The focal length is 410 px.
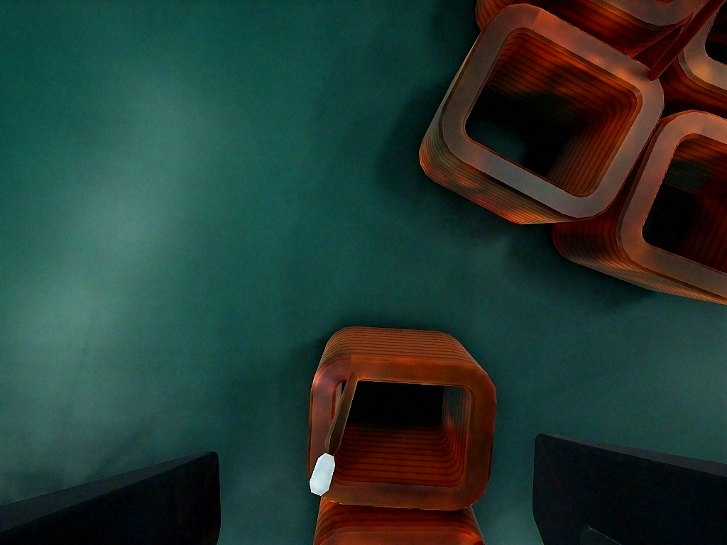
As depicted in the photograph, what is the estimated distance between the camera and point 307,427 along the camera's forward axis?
90 millimetres

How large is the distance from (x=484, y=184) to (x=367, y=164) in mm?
27

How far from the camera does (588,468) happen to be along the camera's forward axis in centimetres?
5.1

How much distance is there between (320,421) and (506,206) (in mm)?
49

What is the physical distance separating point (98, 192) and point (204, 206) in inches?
0.87

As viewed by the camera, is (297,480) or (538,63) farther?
(297,480)

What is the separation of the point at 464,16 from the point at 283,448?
9.7 cm

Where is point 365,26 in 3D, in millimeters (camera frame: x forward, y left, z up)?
(82, 0, 49)

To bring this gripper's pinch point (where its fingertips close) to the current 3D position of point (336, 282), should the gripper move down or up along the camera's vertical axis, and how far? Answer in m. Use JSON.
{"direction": "up", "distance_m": 0.033}

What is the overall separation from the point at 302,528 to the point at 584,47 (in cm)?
10.6

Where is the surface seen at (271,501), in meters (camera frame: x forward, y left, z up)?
(0.091, 0.020, -0.051)

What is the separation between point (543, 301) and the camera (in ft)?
0.284

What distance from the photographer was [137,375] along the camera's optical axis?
0.089 metres

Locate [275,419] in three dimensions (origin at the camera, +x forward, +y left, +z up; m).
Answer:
(0.089, 0.019, -0.032)

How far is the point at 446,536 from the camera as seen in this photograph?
0.221 ft

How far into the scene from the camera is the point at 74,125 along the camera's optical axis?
0.275 feet

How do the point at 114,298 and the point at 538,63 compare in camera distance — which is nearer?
the point at 538,63

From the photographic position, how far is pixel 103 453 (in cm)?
9.1

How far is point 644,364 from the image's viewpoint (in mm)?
88

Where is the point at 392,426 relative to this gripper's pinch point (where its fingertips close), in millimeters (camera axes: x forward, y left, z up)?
(19, -4, 2)

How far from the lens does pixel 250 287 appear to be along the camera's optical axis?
0.087 meters

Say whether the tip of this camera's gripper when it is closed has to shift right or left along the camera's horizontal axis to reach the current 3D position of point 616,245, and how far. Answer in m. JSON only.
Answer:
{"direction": "right", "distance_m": 0.037}

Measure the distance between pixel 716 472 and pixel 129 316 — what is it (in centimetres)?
9.6

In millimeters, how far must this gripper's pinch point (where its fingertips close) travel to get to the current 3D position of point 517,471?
39
